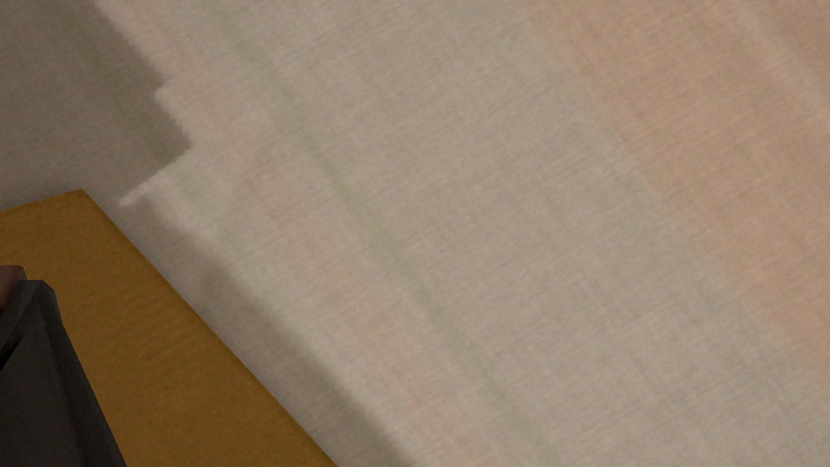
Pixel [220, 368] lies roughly 34.1 cm from the fingertips.
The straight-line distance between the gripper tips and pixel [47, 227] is 36.2 cm.
